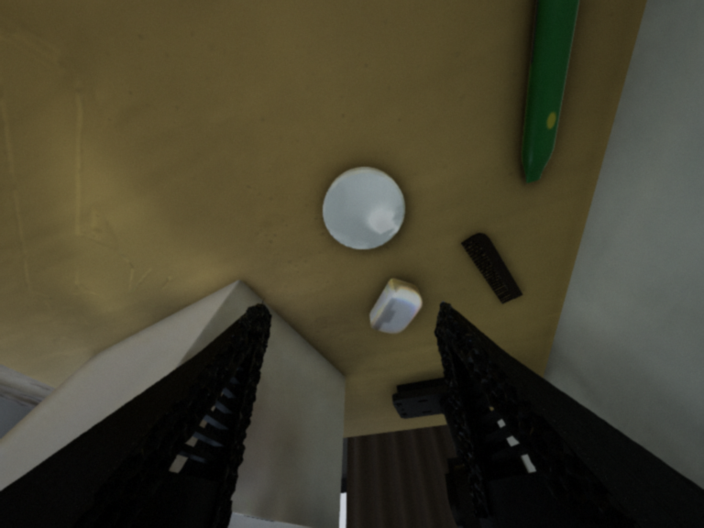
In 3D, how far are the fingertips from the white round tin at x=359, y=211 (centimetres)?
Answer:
8.4
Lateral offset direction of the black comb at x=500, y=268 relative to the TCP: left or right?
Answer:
right
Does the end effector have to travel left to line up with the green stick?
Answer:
no
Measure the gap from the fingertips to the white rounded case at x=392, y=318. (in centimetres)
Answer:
11.8
